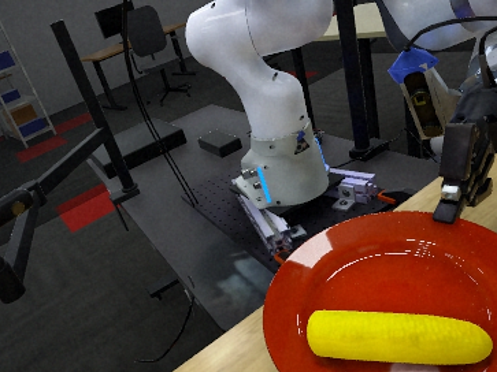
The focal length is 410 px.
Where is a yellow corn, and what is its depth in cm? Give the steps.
Pixel: (352, 331)
Edges: (398, 362), (401, 313)
Apparent size = sqrt((401 - 398)^2 + (362 - 313)^2) = 49 px
Real size: about 4.1 cm
Distance from the camera = focal length * real size / apparent size = 410 * 4.1 / 49 = 34.3 cm
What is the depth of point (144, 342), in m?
1.72
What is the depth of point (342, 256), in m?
0.48
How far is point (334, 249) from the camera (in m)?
0.49
